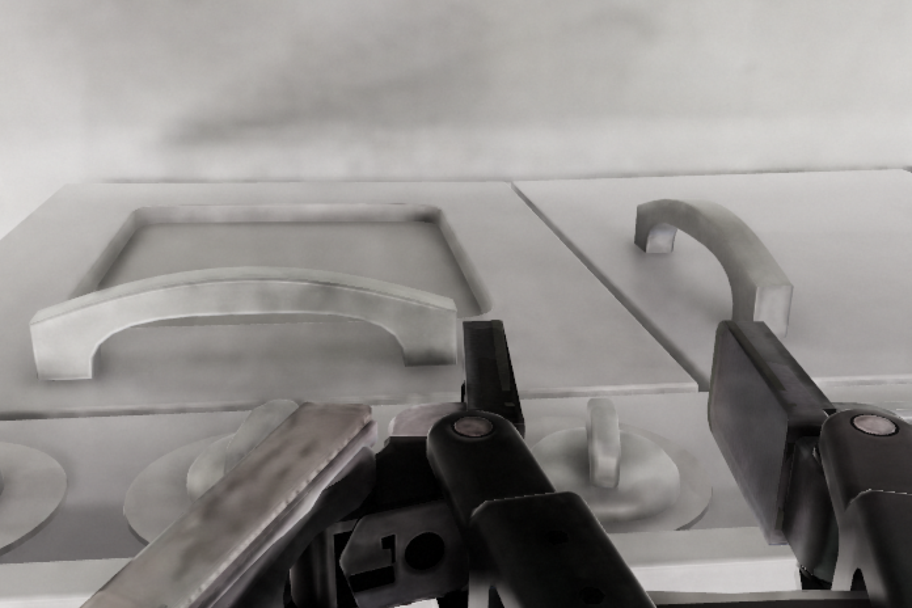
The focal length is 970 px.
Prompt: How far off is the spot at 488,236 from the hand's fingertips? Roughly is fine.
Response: about 10 inches

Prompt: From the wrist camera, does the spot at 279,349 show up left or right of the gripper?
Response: left

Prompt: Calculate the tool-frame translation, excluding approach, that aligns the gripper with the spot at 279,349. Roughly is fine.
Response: left 3 inches, then down 2 inches

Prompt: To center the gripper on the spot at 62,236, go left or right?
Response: left

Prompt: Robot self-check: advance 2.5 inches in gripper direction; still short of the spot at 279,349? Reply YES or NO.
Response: YES

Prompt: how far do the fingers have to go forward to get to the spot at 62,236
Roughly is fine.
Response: about 10 inches

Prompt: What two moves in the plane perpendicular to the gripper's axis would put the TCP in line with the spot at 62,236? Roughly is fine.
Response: left 8 inches, then down 2 inches

